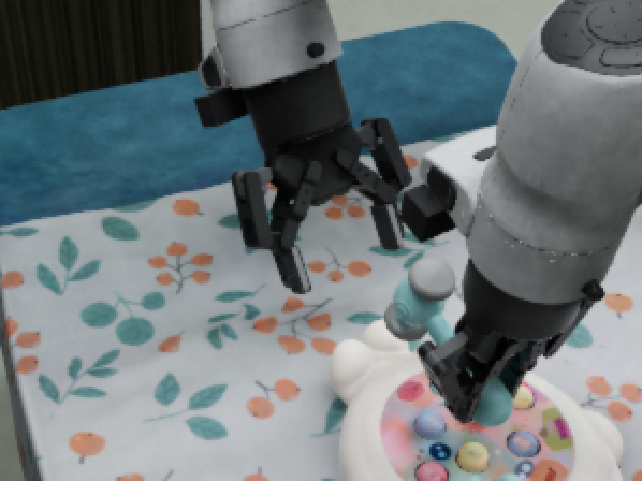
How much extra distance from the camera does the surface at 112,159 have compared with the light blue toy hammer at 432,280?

374mm

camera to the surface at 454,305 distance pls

1061mm

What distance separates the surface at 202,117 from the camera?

916mm

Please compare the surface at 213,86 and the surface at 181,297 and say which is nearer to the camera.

The surface at 213,86

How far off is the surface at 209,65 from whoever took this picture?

901mm

